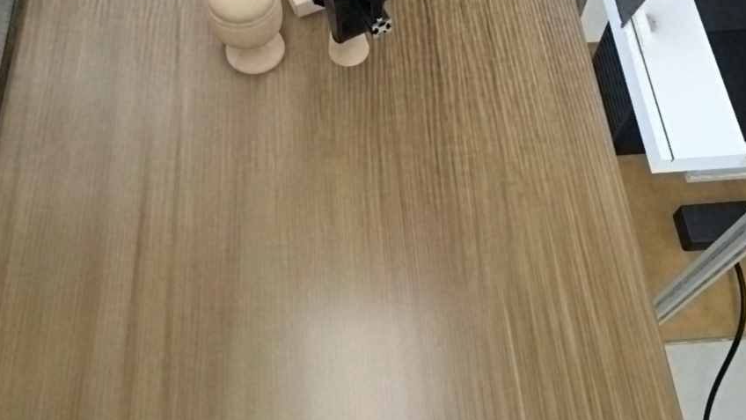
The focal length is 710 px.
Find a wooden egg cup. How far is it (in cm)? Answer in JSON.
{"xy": [255, 57], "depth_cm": 49.8}
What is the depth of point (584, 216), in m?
0.448
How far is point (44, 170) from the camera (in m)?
0.469
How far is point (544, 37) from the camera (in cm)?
51.7
